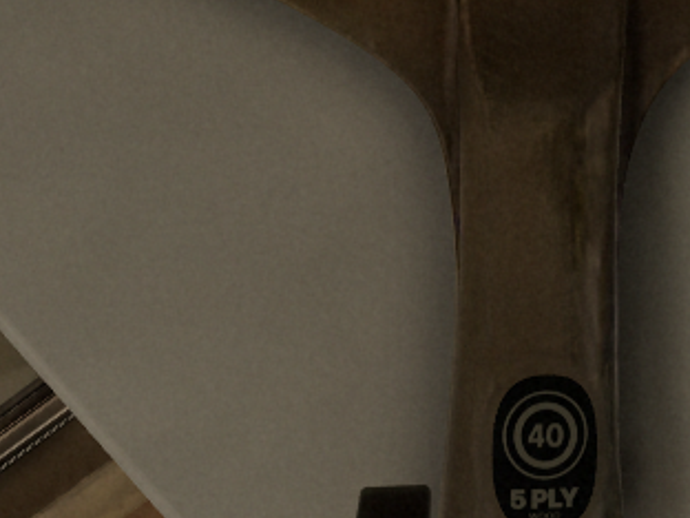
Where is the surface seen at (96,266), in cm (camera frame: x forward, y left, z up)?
(25.9, 4.0, -0.1)

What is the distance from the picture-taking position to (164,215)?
0.257m

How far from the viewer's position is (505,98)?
23.3 centimetres

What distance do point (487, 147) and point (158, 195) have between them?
0.056 meters

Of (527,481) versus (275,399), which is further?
(275,399)

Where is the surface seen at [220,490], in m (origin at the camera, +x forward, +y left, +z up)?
(0.268, 0.021, -0.039)

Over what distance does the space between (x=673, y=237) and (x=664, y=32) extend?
37 mm

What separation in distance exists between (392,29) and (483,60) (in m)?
0.015

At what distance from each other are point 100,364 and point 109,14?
0.057 m

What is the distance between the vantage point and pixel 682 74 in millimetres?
251

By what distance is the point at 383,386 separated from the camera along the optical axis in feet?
0.866

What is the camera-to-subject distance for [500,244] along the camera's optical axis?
23.6 centimetres

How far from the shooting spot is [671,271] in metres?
0.259

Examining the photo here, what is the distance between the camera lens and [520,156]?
23.3 centimetres

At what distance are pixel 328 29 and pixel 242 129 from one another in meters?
0.021

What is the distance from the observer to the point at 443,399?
10.42 inches

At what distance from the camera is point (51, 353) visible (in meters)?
0.262

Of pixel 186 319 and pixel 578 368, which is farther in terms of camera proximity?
pixel 186 319

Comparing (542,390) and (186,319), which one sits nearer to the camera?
(542,390)

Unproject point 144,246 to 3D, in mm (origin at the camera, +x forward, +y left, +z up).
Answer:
(258, 32, 2)

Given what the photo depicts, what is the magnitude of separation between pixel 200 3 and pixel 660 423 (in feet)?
0.337
